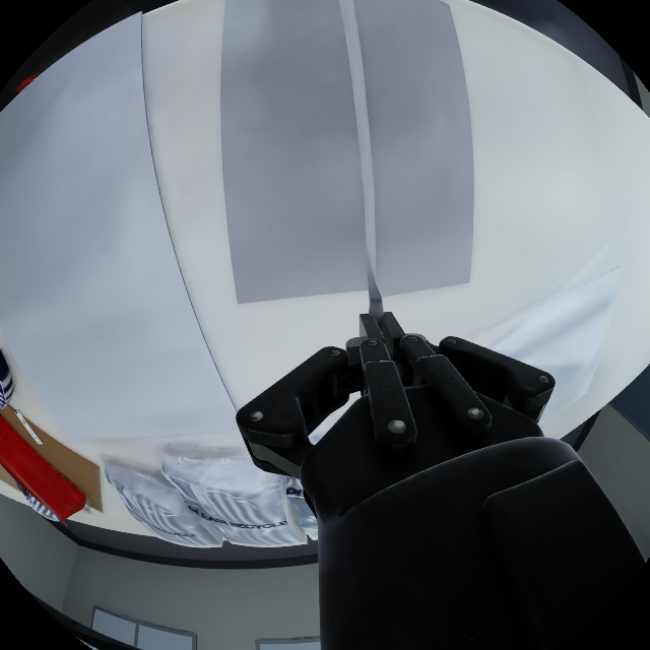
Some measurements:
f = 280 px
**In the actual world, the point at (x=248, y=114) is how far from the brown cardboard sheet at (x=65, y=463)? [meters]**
0.881 meters.

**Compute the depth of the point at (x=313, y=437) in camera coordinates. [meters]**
0.415 meters.

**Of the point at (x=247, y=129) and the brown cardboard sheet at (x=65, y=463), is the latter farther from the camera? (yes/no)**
Yes.

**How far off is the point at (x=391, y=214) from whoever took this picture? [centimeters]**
29.6 centimeters.

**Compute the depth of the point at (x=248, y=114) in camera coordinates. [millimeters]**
248 millimeters.

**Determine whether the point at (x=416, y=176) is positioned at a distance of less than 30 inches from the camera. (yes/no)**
Yes.

